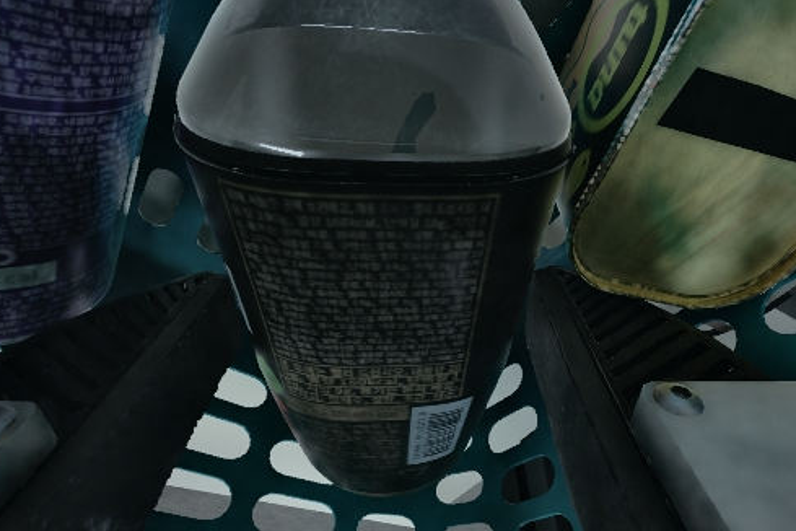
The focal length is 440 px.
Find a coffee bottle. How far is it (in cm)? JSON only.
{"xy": [336, 197], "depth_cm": 6.2}
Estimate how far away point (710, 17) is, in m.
0.067
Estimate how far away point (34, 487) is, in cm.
6.3
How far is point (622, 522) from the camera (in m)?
0.063
